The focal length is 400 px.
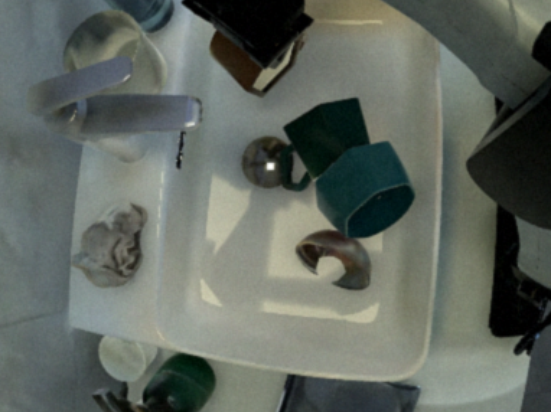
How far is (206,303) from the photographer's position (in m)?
0.51

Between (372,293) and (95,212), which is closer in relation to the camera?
(95,212)

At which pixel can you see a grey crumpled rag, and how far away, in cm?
[107, 258], 41.0 cm

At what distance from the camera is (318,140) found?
426 millimetres

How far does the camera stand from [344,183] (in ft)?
1.30

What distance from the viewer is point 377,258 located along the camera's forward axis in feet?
1.59

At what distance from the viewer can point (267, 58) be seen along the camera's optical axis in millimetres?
331

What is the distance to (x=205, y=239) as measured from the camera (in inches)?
20.24

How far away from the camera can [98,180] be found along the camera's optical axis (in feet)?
1.47

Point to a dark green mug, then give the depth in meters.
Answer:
[315,127], 0.424 meters

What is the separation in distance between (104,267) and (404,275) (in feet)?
1.12

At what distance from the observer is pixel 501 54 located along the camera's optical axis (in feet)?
0.38

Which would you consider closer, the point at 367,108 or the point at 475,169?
the point at 475,169

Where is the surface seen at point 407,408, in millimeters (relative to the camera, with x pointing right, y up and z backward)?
(177, -291, -494)

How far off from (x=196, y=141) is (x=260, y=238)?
14.8cm

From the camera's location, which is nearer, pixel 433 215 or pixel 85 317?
pixel 433 215

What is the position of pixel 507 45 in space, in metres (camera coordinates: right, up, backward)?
(0.079, 0.052, -0.111)

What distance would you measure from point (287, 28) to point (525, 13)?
25.7cm

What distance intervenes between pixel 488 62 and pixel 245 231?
411 millimetres
